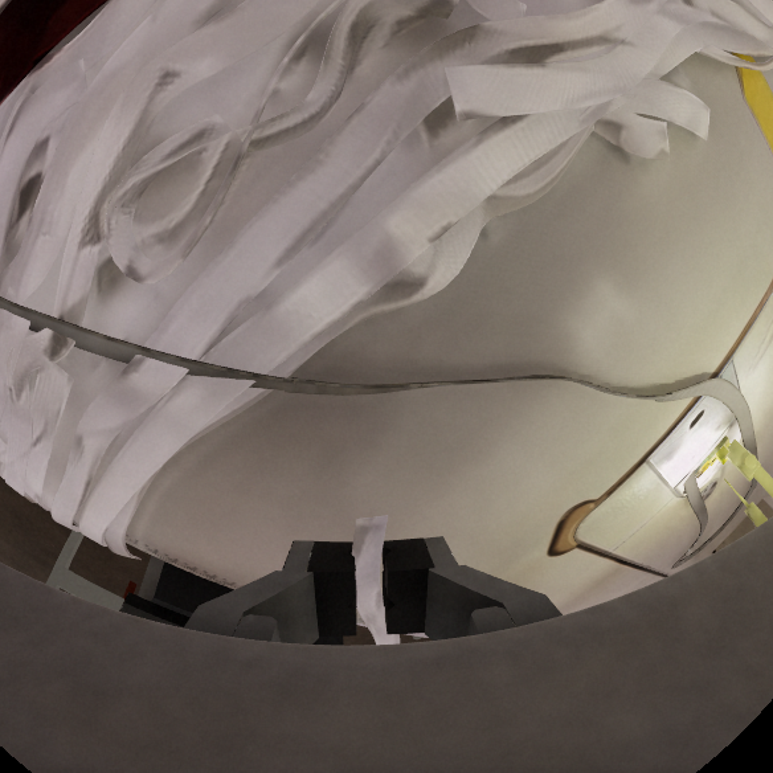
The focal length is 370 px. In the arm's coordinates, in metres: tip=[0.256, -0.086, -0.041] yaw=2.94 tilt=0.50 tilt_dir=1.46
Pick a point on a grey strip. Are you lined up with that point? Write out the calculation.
Grey strip: at (745, 426)
Spot straight below the gripper: (359, 463)
Offset right in the image ≈ 0.233 m
Offset up in the image ≈ -0.019 m (as if seen from straight overhead; perspective puts the point's pixel above the landing spot)
Image right, in the arm's axes = (cos(yaw), sin(yaw)) = (cos(2.94), sin(2.94)) = (-0.980, 0.200)
Image up, in the arm's axes = (-sin(yaw), cos(yaw)) = (-0.200, -0.980)
Move = offset right × image right + offset up × image up = 0.233 × (-0.980, 0.200) + (-0.019) × (-0.200, -0.980) = (-0.225, 0.065) m
Target = tip + move = (0.256, -0.086) + (-0.225, 0.065) = (0.031, -0.021) m
Distance to move = √((-0.225)² + 0.065²) = 0.234 m
Lined up (within 0.02 m)? 0.234 ≥ 0.02, so no
